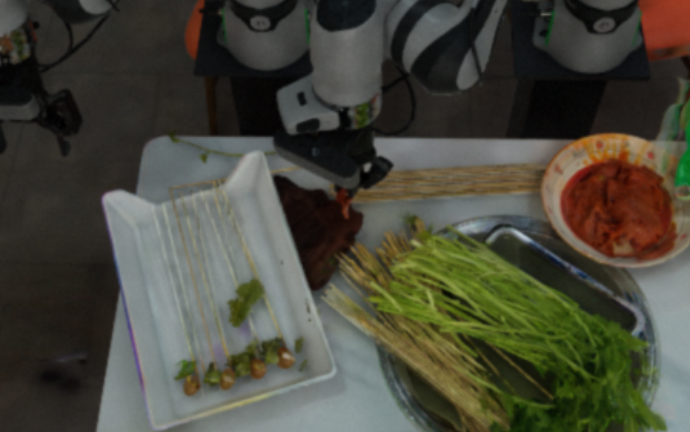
### How far into the scene is point (627, 358), counting from the camera (centimeters)? Return JSON.
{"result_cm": 132}

### I want to know how far point (604, 33) is from the camera. Use centimeters. Return JSON.
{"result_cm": 154}

### Checking: how far is point (291, 17) from my camera right now (centimeters)? Return JSON.
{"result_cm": 157}

### closer one? point (226, 6) / point (421, 394)
Return JSON.
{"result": "point (421, 394)"}

### distance from camera to point (598, 33) (centimeters)? Return JSON.
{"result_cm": 155}

